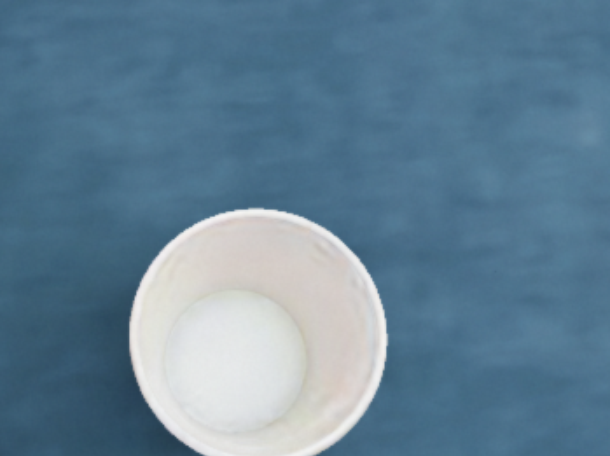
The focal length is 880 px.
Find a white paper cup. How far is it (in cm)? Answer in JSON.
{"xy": [308, 343], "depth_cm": 33.3}
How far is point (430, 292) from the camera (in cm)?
35.3
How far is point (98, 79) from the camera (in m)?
0.361
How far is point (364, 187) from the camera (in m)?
0.360
